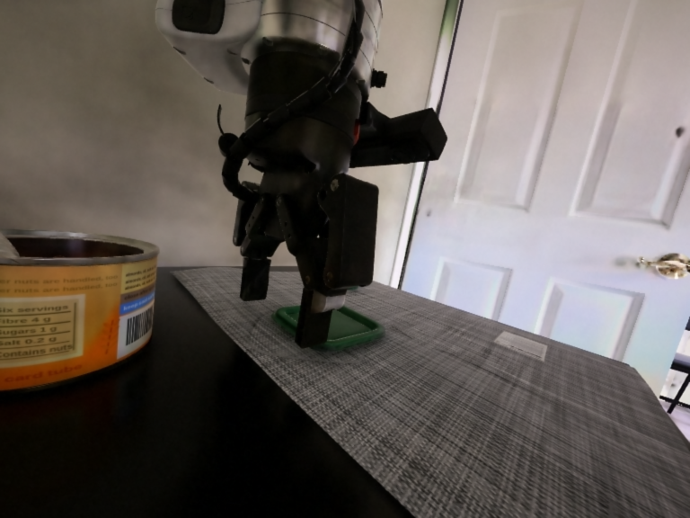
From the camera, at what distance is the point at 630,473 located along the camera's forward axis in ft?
0.41

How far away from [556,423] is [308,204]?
0.669 feet

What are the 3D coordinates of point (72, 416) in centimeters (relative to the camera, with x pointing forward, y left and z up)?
(10.4, 11.4, -6.6)

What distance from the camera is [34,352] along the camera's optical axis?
4.31 inches

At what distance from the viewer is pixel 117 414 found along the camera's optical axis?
10.9cm

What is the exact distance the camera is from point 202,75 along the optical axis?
0.18 metres

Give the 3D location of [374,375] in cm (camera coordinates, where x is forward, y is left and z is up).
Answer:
(17.1, -2.0, -8.0)

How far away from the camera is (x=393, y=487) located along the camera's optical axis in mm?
96

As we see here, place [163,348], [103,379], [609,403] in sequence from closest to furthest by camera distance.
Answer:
[103,379]
[163,348]
[609,403]

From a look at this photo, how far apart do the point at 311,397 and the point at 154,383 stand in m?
0.08

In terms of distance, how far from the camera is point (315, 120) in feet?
0.47

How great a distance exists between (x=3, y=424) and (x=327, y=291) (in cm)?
13.7

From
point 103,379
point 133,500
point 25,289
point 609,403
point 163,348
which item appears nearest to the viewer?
point 133,500

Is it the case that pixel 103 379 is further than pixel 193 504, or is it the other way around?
pixel 103 379

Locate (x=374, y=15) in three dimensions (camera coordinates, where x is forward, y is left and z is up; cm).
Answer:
(14.8, -1.7, 14.5)

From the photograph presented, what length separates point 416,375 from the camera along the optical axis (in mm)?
180

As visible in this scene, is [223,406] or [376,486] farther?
[223,406]

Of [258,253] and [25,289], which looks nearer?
[25,289]

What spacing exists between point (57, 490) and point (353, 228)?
13.9 cm

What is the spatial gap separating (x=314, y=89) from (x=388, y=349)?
7.66 inches

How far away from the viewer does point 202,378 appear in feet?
0.46

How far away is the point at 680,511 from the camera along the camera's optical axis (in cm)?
10.7

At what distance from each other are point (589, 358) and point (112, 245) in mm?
466
